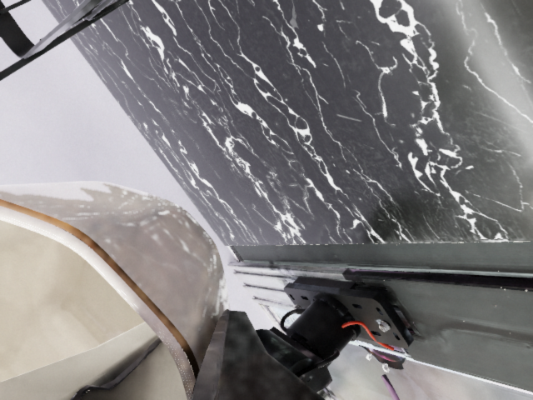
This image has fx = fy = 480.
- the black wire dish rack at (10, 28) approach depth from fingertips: 27.9 cm
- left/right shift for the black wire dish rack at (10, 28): left 17.1 cm
